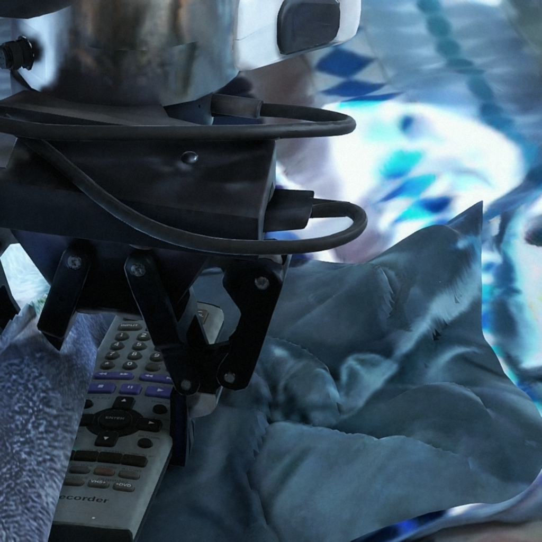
Prompt: In this image, which is closer: pixel [340, 16] or pixel [240, 256]?
Response: pixel [240, 256]

Prompt: Please give distance of pixel [480, 234] from pixel [219, 433]. [inches] Just the number.
Response: 8

Prompt: Camera-to-pixel [64, 255] range, in inches? Just the number.
Response: 27

Prompt: Which has the larger distance to the camera, pixel [480, 234] or pixel [15, 294]?
Response: pixel [480, 234]

Prompt: Find the depth of pixel [107, 535]. [inches] Just the number.
Response: 26

